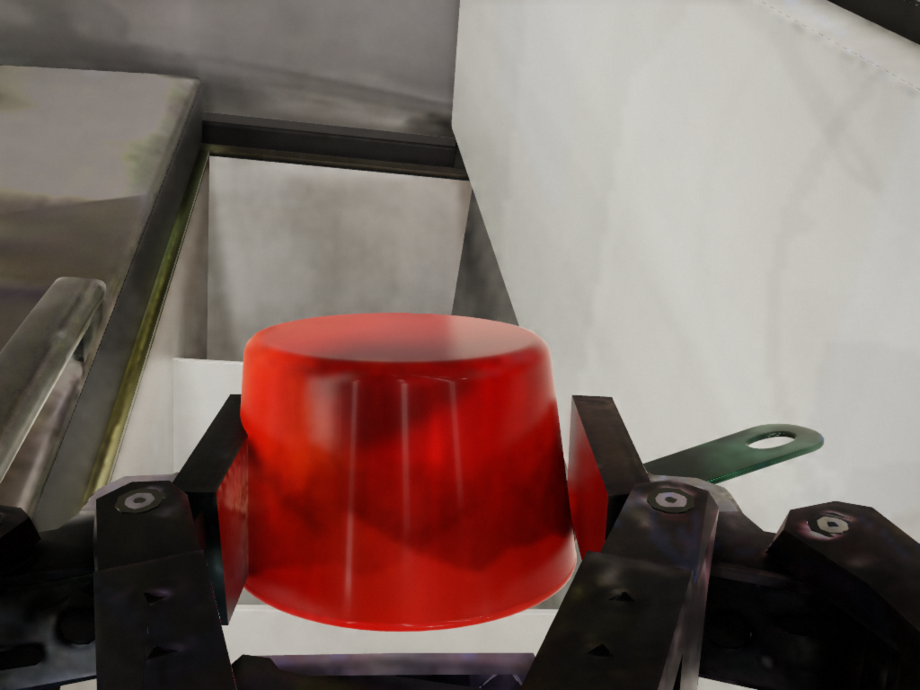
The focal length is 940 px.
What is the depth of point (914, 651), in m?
0.095
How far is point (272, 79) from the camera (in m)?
1.313
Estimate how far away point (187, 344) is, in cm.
112.1
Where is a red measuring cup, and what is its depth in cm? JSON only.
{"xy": [440, 437], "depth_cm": 13.4}
